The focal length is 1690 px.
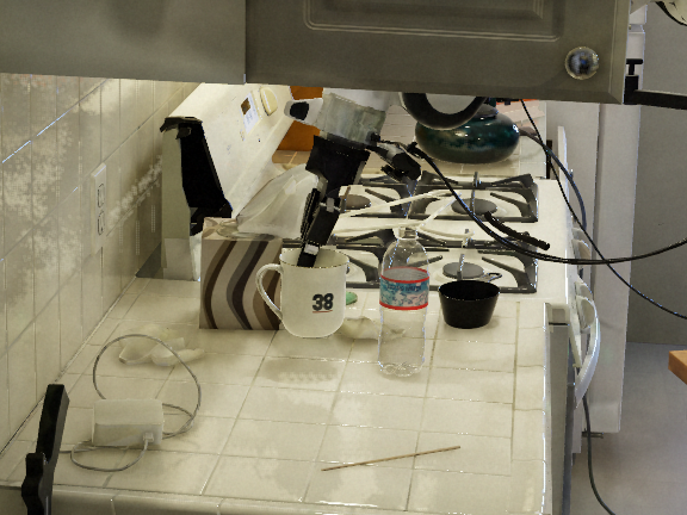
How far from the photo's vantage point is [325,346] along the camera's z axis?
231.1 cm

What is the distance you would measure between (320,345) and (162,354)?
0.227 meters

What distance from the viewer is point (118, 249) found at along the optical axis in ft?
8.100

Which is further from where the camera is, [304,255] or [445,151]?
[445,151]

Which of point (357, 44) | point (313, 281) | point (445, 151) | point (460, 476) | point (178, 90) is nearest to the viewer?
point (357, 44)

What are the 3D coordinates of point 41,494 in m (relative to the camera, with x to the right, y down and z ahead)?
(-0.309, 0.242, 1.734)

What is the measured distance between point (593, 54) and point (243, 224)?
850mm

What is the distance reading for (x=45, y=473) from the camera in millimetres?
1747

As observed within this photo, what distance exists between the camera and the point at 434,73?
1.670 m

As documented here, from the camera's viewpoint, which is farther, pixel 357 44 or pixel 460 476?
pixel 460 476

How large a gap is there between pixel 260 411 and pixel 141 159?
64.2 cm

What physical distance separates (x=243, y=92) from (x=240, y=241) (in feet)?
1.896

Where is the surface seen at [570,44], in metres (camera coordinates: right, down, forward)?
(0.220, -0.206, 1.638)

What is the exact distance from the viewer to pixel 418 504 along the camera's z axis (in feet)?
6.030

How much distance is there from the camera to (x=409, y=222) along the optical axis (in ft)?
9.698

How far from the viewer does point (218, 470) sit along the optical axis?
191.0 centimetres

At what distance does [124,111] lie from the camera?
8.047ft
